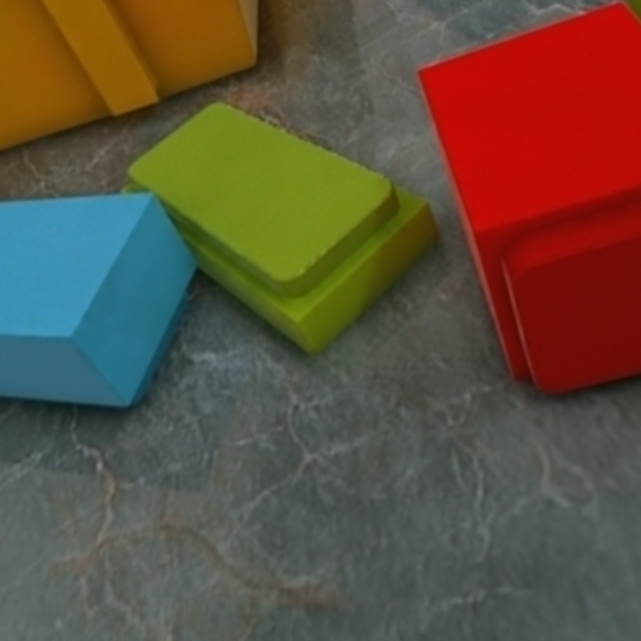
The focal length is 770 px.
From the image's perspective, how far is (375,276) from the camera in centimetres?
13.1

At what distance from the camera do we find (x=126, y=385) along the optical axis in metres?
0.128

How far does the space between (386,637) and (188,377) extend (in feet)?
0.183

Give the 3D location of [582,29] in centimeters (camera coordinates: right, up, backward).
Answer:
(3.8, 4.3, -11.1)

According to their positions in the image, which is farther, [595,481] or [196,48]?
[196,48]

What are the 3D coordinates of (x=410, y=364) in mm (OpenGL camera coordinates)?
(14, -6, -123)

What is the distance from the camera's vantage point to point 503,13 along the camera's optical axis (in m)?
0.177

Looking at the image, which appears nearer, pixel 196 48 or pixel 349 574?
pixel 349 574

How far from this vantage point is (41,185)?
196 mm

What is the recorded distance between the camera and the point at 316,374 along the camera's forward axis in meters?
0.128

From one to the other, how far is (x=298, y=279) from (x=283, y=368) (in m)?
0.016

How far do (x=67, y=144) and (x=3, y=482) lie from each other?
4.11 inches

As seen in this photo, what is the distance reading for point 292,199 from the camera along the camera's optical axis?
5.32 inches

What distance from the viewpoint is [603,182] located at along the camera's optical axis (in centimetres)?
9.1

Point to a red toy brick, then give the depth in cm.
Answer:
[625,209], 9.1 cm

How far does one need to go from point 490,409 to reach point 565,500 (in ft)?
0.054

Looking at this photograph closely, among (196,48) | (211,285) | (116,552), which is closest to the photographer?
(116,552)

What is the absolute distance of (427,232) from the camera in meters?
0.135
